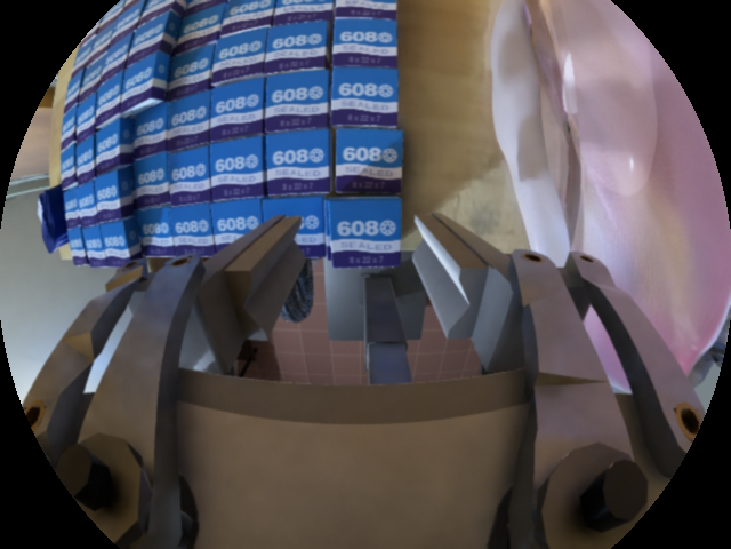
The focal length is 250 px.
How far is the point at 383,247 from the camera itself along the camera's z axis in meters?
0.13

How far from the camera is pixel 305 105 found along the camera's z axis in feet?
0.37

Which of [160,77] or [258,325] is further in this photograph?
[160,77]

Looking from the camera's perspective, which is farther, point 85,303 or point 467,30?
point 85,303

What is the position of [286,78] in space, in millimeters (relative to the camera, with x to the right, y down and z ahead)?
(-44, -107, 105)

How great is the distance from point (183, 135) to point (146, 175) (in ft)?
0.14

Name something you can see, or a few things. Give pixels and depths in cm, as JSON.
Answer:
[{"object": "stacked blue box", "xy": [376, 166], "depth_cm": 12.6}]

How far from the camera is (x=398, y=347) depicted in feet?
2.62

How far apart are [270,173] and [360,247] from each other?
6.6cm

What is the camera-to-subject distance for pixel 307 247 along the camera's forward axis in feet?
0.47

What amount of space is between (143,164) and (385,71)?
168 mm

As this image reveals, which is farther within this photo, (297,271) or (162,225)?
(162,225)

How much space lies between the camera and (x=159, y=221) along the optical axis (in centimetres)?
13.2

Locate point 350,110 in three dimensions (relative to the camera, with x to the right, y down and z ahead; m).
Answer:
(-0.008, -0.087, 0.115)

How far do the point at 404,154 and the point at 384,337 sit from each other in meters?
0.75

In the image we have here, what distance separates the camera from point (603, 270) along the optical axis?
0.134 feet

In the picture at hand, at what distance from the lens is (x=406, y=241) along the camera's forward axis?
0.512 ft

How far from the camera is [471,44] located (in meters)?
0.11
